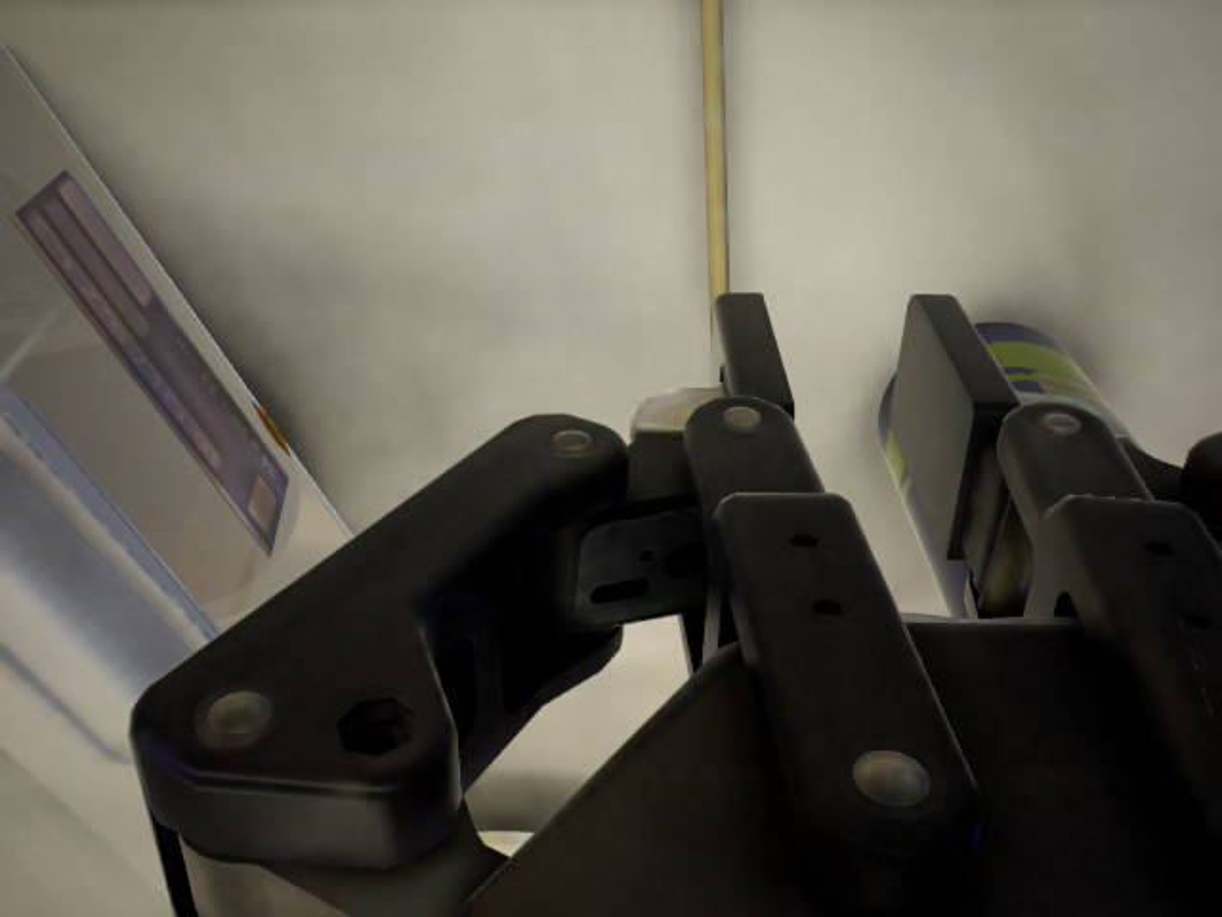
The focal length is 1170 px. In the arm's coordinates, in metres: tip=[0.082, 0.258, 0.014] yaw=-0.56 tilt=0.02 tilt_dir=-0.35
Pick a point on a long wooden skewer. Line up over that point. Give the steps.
Long wooden skewer: at (716, 247)
Spot straight below the gripper: (745, 147)
Error right in the image ≈ -0.006 m
Error up in the image ≈ -0.021 m
Image right, in the arm's axes = (cos(yaw), sin(yaw)) = (cos(-0.56), sin(-0.56)) = (0.847, -0.531)
Image up, in the arm's axes = (-sin(yaw), cos(yaw)) = (0.531, 0.847)
Move = error right × image right + error up × image up = -0.006 × (0.847, -0.531) + (-0.021) × (0.531, 0.847) = (-0.016, -0.015) m
Goal = tip + move = (0.082, 0.258) + (-0.016, -0.015) = (0.066, 0.243) m
Distance to move = √((-0.016)² + (-0.015)²) = 0.022 m
Lined up to begin with (within 0.02 m)? 0.022 ≥ 0.02, so no
